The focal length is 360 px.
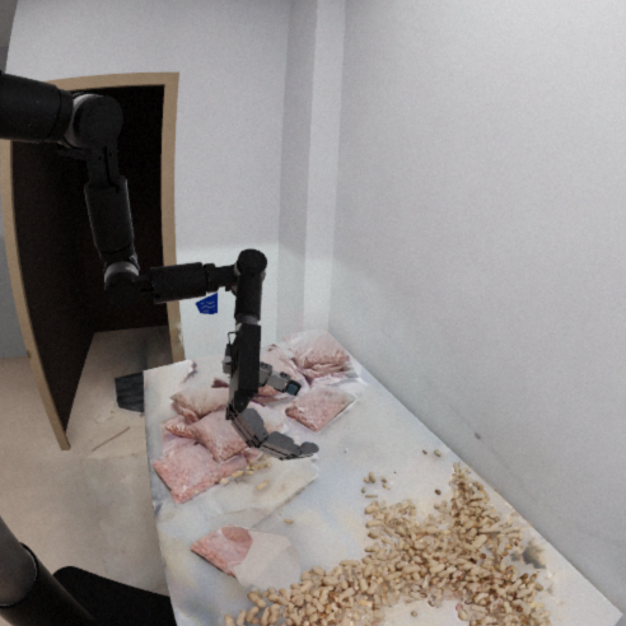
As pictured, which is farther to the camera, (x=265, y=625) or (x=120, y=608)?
(x=120, y=608)

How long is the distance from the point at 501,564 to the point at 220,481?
690 millimetres

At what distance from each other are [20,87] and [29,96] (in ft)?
0.071

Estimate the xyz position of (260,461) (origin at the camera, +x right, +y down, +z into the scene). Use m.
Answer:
(-0.145, 0.406, 0.937)

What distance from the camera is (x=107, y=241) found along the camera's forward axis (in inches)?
23.22

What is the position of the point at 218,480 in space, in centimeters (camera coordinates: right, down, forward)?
(-24.2, 42.7, 84.3)

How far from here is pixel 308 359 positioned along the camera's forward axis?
1.265 meters

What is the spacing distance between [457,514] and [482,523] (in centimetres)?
7.6

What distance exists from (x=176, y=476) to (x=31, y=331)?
52.62 inches

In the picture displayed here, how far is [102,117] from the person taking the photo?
472 mm

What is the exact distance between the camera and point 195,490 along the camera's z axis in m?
0.802

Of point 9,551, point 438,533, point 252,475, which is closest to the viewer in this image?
point 9,551

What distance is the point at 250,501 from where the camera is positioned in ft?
2.646

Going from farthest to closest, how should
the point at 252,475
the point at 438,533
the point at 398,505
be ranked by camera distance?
the point at 252,475 → the point at 398,505 → the point at 438,533

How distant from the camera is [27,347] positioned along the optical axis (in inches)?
59.66

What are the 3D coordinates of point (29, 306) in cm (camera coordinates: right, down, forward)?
(-159.1, -1.8, 162.1)

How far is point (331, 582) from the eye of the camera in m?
0.576

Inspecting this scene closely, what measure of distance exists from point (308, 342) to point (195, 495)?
2.279 ft

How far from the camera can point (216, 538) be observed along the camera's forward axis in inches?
26.34

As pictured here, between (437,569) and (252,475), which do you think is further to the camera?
(252,475)

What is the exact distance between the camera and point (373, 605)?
53.8 centimetres

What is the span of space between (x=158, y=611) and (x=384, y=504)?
758mm

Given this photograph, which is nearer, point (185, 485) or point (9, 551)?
point (9, 551)
